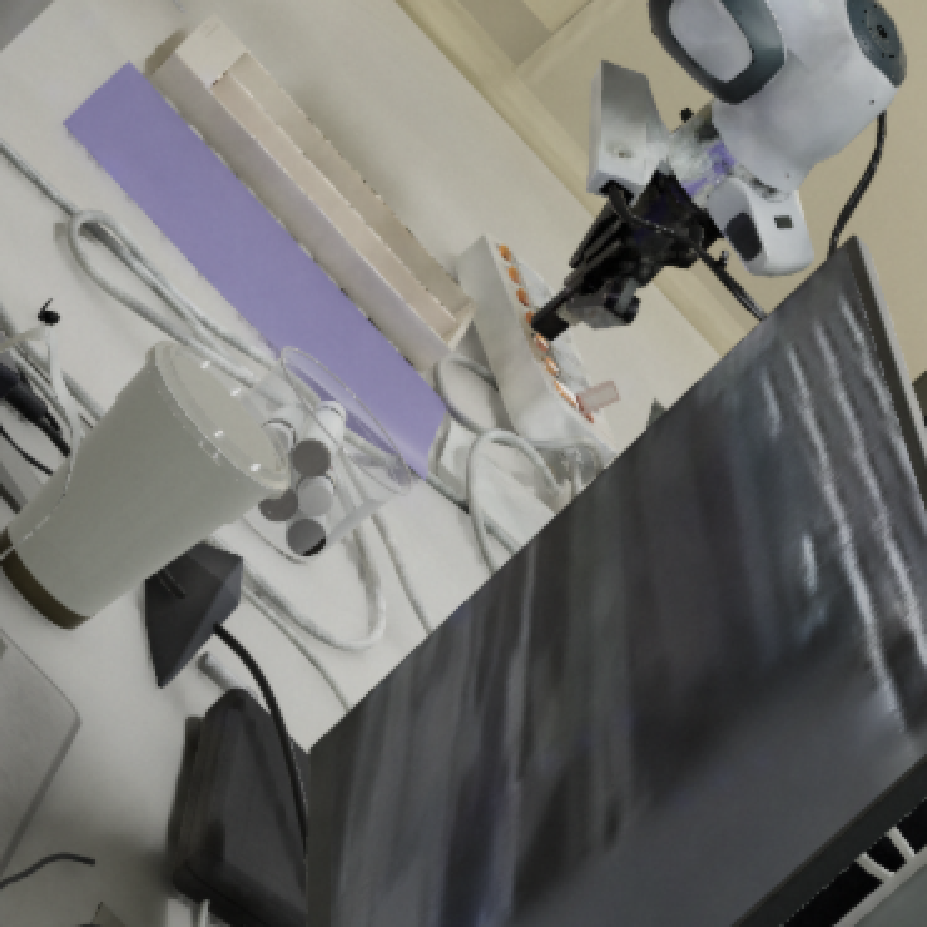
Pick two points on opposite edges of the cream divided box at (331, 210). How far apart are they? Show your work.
Actual size ≈ 28.4 cm
Endpoints: (180, 43), (454, 347)
Apparent size = √((454 - 180)² + (347 - 43)²) = 409 px
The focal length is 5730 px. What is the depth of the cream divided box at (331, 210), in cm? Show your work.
Depth = focal length · actual size / apparent size = 5730 · 28.4 / 409 = 397.9 cm
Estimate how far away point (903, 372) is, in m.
2.62
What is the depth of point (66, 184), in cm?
355.9
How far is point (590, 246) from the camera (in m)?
4.08
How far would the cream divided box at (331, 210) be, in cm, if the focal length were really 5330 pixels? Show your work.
Depth = focal length · actual size / apparent size = 5330 · 28.4 / 409 = 370.1 cm
